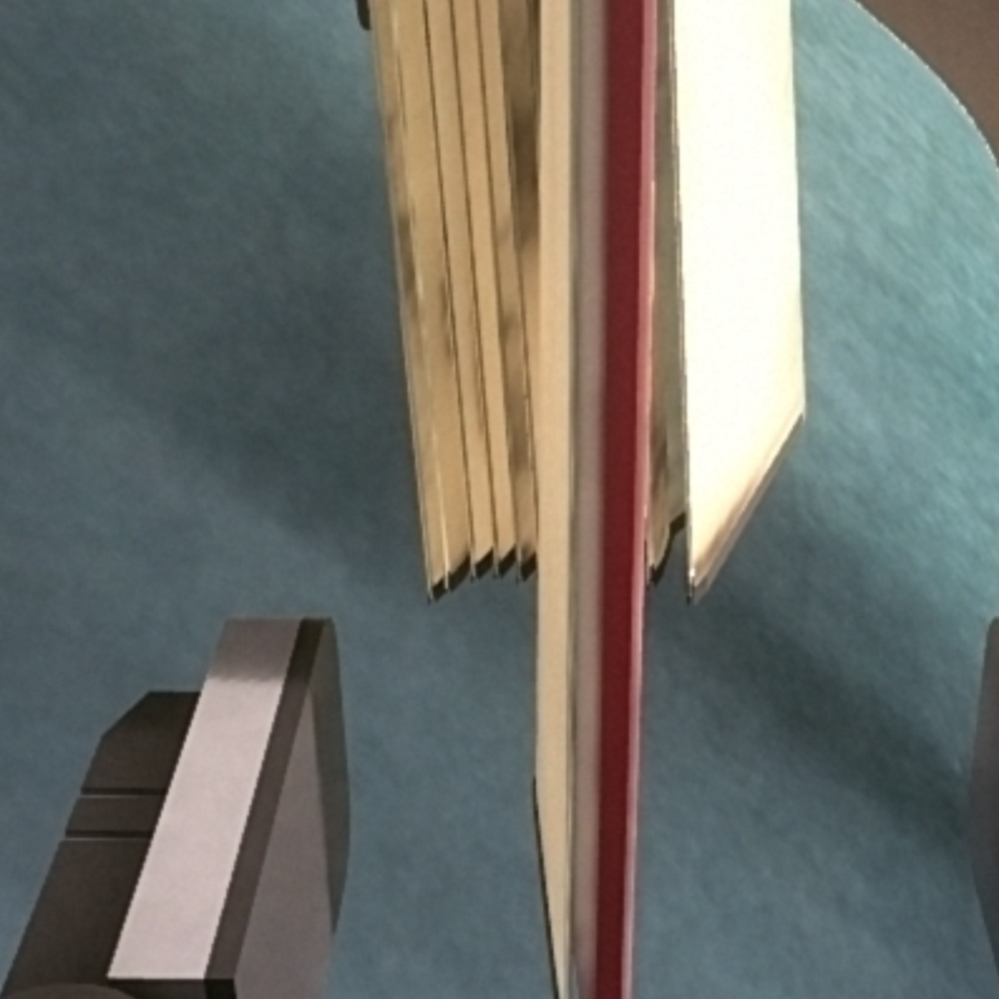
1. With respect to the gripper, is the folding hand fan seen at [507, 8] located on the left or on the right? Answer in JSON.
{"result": "left"}
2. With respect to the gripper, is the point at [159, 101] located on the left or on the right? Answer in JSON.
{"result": "left"}
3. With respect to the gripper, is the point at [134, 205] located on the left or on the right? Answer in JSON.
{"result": "left"}
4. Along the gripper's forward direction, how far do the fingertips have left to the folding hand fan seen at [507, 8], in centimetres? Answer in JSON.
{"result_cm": 4}
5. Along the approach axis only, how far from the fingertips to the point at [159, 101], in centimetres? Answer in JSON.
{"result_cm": 39}
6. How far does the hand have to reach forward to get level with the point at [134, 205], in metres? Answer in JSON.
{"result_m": 0.35}
